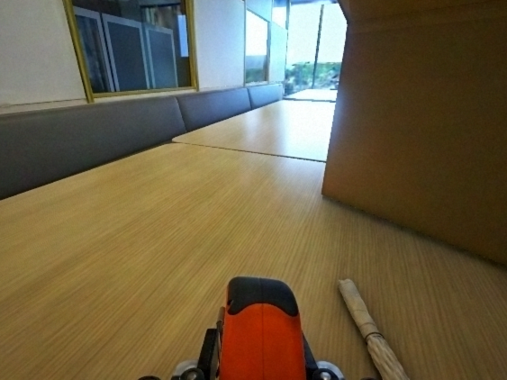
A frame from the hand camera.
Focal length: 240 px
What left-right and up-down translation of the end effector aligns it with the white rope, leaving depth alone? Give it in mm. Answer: 95 millimeters right, 20 millimeters down
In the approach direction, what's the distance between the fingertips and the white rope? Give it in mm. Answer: About 19 millimeters
